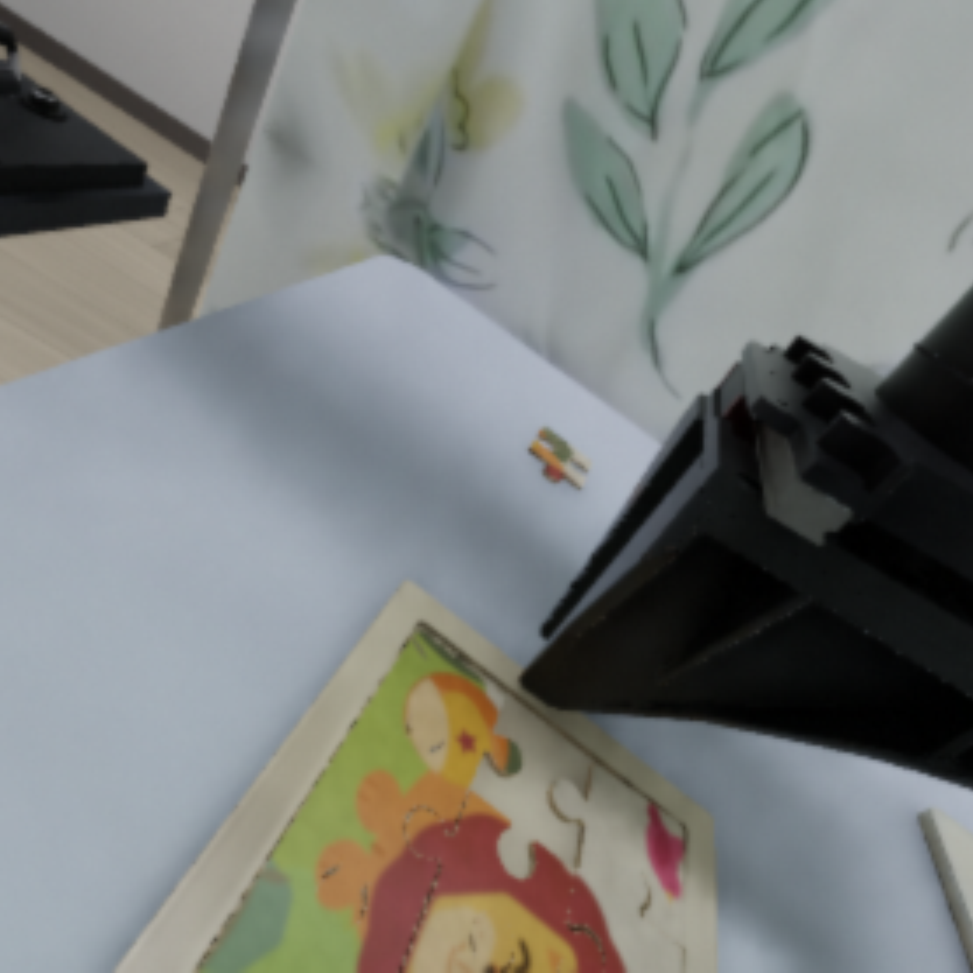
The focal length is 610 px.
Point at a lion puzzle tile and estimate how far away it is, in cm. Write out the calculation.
Pixel: (386, 764)
Opposite edges: (333, 927), (416, 710)
Span in the image = sqrt((416 - 333)^2 + (927 - 710)^2) = 232 px
Real span ≈ 4.6 cm
Depth = focal length * real span / span in the image = 610 * 4.6 / 232 = 12.1 cm
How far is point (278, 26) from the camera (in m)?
0.375
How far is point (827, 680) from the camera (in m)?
0.123
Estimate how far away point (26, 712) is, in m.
0.110
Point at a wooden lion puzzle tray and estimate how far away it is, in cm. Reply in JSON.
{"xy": [187, 911], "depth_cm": 9.8}
